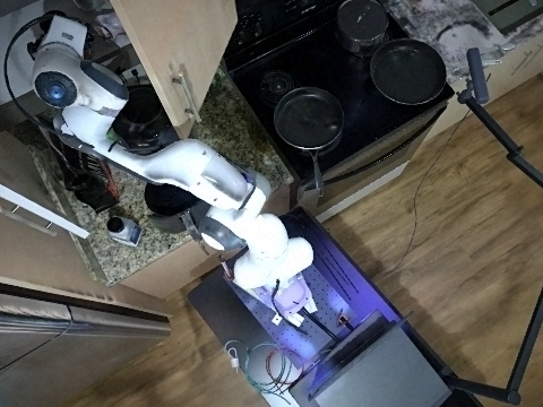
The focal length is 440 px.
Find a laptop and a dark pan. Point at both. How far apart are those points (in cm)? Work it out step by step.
Laptop: pixel (355, 379), depth ≈ 153.9 cm
Dark pan: pixel (398, 69), depth ≈ 184.6 cm
Gap in the image plane ≈ 119.9 cm
Depth gap = 184.6 - 153.9 = 30.7 cm
Distance = √(gap in the image plane² + depth gap²) = √(119.9² + 30.7²) = 123.8 cm
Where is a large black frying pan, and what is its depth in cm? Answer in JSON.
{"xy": [295, 113], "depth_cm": 177.1}
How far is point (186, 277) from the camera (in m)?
2.29
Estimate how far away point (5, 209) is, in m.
0.84
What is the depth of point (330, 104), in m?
1.78
